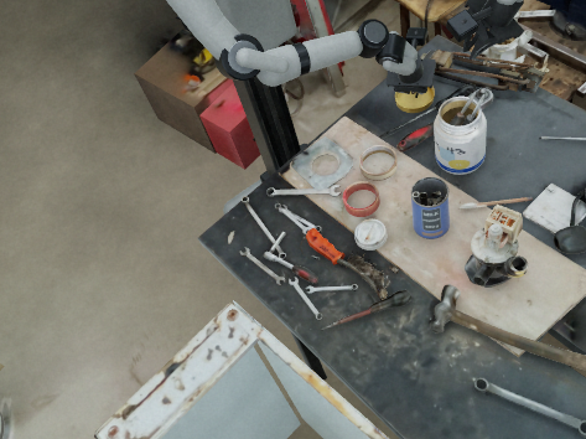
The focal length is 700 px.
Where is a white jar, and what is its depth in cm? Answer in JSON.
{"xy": [466, 146], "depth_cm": 143.8}
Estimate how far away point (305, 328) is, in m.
1.43
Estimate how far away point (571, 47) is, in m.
1.72
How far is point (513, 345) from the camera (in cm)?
127.6
